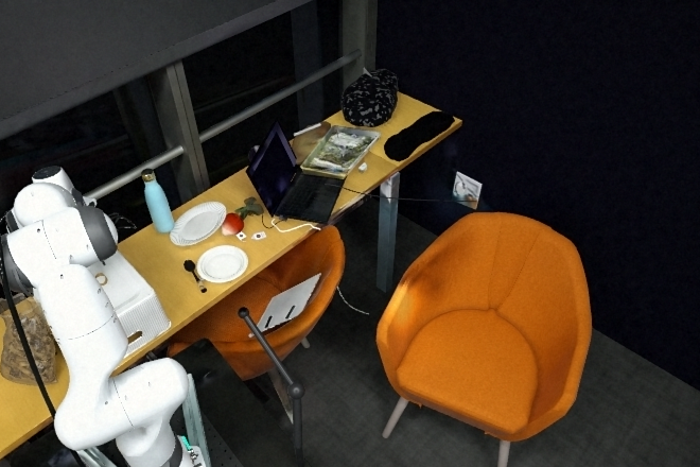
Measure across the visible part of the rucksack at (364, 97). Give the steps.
True size: about 24.8 cm
Edge pixels: (341, 97), (397, 97)
Size in the image = 397 - 341 = 56 px
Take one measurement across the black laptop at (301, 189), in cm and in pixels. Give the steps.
True size: about 34.9 cm
Edge pixels: (256, 152), (330, 213)
Size in the image = sqrt((330 - 256)^2 + (213 - 152)^2) = 96 px
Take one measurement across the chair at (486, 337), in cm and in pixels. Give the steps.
True size: about 73.5 cm
Edge pixels: (451, 416), (540, 221)
Size in the image = sqrt((540 - 451)^2 + (416 - 221)^2) = 214 px
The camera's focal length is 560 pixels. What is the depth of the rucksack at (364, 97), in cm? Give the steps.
Distance = focal length * true size / size in the image = 560 * 24.8 / 56 = 248.0 cm
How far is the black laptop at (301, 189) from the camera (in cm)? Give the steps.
Distance = focal length * true size / size in the image = 560 * 34.9 / 96 = 203.6 cm
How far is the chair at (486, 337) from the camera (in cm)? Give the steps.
Distance = focal length * true size / size in the image = 560 * 73.5 / 214 = 192.3 cm
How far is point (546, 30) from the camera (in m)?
1.993
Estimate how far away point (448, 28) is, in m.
2.281
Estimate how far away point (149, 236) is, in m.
2.042
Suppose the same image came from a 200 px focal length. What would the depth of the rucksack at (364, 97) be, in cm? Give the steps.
Distance = focal length * true size / size in the image = 200 * 24.8 / 56 = 88.6 cm
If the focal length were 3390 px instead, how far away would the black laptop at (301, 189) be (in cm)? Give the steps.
Distance = focal length * true size / size in the image = 3390 * 34.9 / 96 = 1232.4 cm
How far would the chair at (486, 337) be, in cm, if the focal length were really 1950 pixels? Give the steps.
Distance = focal length * true size / size in the image = 1950 * 73.5 / 214 = 669.7 cm
